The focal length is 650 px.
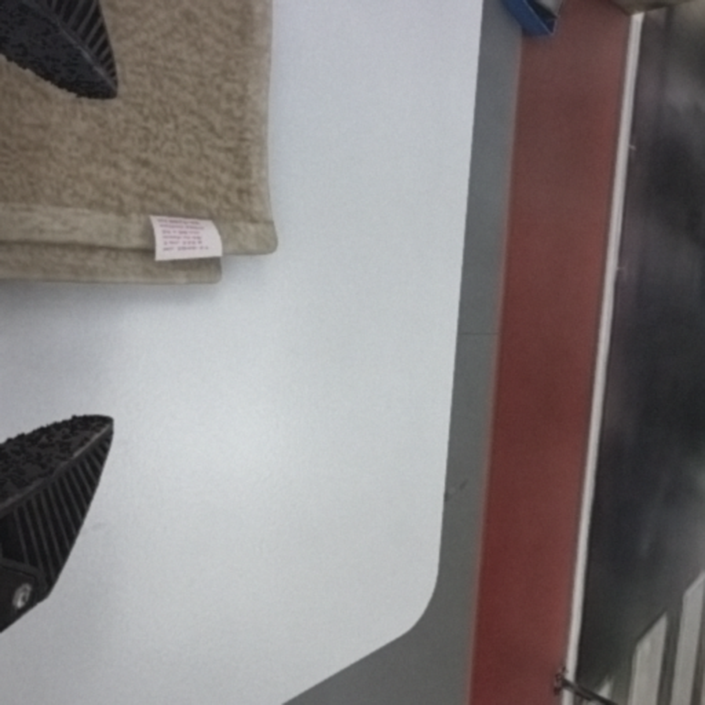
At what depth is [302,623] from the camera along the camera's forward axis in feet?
1.23

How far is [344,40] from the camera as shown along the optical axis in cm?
34.4

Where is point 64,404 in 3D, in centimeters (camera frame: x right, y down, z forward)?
(-11.5, 2.1, 25.8)

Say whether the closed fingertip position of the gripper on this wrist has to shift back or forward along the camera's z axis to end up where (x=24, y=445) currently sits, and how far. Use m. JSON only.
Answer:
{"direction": "back", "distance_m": 0.043}

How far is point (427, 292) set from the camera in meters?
0.42

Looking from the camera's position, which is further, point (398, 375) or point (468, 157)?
point (468, 157)

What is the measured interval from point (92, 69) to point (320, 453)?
0.829 feet

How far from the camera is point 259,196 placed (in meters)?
0.29

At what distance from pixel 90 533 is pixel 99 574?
0.066 feet

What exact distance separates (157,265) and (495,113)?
6.088 feet

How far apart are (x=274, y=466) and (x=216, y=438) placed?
0.04m

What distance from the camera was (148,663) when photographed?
0.30 metres

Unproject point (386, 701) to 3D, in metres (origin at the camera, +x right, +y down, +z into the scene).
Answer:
(0.096, 0.998, 1.854)

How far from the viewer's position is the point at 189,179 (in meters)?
0.27

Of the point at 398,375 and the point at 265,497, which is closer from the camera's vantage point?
the point at 265,497

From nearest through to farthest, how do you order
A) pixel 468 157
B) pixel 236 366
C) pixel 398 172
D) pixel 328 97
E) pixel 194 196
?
pixel 194 196
pixel 236 366
pixel 328 97
pixel 398 172
pixel 468 157

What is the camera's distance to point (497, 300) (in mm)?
2061

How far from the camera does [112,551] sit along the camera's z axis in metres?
0.28

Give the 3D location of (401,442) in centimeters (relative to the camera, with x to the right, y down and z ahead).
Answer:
(3.2, 5.9, 42.4)

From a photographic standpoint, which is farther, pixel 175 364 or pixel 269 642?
pixel 269 642

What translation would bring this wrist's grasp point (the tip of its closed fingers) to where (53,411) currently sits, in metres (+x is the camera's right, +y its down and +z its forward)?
(-0.050, 0.050, 0.057)

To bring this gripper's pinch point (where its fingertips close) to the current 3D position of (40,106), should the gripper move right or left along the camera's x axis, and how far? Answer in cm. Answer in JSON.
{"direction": "left", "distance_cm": 4.2}

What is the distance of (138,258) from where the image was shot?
26.5 cm

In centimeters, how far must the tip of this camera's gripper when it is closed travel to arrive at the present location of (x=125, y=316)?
8.0

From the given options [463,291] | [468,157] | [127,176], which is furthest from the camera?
[463,291]

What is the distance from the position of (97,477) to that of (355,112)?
0.853 ft

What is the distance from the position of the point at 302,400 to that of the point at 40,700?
0.18 metres
